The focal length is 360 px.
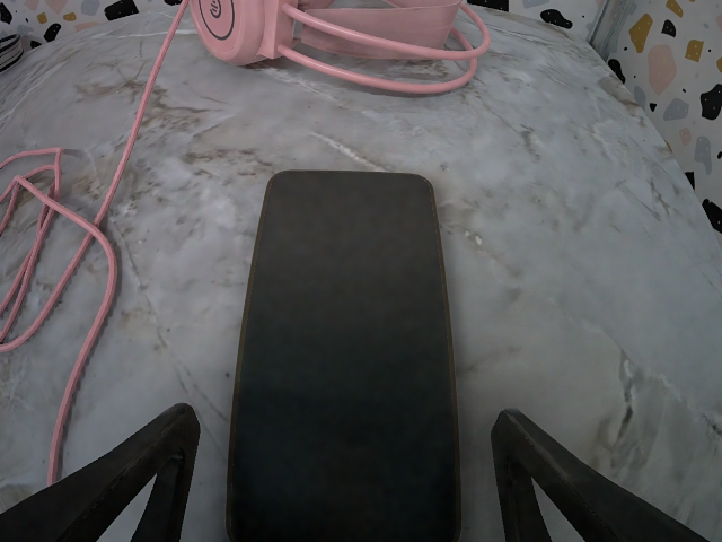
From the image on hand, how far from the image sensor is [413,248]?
142 millimetres

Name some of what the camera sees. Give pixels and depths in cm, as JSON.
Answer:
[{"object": "phone", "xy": [307, 403], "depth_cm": 11.1}, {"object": "pink headphones", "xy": [276, 29], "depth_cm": 17.6}, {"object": "pink cable", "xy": [58, 436], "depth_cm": 10.0}]

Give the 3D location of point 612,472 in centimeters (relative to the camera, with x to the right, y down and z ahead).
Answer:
(10.4, 8.3, 10.7)

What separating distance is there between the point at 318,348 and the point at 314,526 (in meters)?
0.060

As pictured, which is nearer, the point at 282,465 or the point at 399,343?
the point at 282,465

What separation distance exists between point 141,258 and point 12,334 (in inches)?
3.50

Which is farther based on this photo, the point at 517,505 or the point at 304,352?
the point at 304,352

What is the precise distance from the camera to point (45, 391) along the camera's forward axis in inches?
4.38

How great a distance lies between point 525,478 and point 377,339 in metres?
0.067

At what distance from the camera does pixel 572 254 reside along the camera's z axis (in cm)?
15.8

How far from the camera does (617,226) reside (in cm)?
17.0

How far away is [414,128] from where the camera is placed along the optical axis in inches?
7.69

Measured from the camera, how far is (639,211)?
0.178 m

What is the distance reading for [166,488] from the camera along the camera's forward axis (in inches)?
3.06

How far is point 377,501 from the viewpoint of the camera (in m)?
0.097

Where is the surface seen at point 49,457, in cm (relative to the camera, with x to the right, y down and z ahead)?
(-13.2, 7.9, 9.7)

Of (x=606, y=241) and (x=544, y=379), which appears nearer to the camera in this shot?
(x=544, y=379)

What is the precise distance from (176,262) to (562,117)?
10.28 inches
